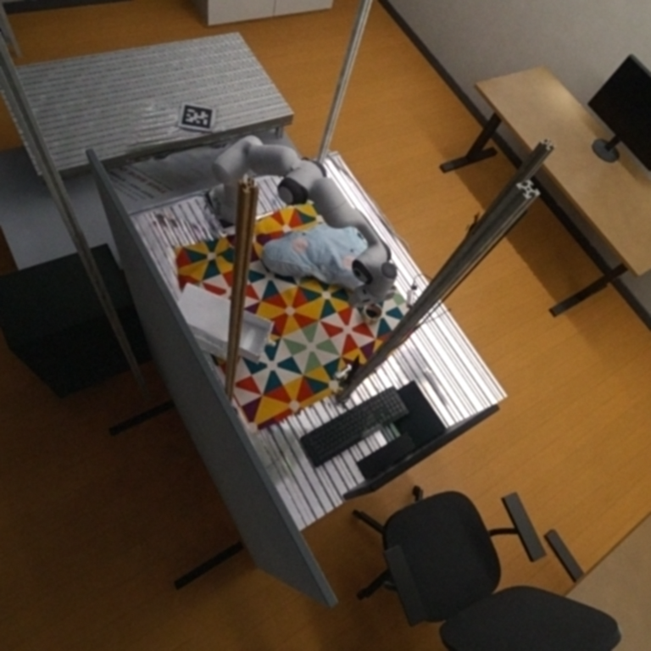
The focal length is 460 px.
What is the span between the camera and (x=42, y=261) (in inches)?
87.26

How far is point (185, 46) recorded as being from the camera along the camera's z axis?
2725 mm

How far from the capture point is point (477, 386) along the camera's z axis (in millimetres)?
2089

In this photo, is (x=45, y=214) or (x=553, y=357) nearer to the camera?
(x=45, y=214)

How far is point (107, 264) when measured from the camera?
2.004 metres

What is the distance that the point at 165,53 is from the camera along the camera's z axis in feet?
8.740

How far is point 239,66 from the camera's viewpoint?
9.036 feet

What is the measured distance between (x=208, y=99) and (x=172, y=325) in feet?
6.387

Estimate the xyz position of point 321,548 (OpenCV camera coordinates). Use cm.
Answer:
(-1.9, 113.7, 235.7)

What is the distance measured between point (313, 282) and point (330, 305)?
0.135m

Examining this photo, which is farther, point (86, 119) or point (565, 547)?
point (565, 547)

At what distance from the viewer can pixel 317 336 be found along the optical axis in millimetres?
2012

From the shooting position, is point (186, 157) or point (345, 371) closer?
point (345, 371)

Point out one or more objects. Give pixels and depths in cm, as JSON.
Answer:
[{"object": "marker board", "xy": [191, 114], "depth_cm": 249.8}, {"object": "keyboard", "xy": [361, 426], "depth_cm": 186.9}]

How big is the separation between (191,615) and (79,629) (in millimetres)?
468

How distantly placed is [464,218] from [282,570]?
2.950 metres

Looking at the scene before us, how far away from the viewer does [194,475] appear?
2.368 meters

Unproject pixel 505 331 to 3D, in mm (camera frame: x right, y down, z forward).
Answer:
(1238, 38, 3183)
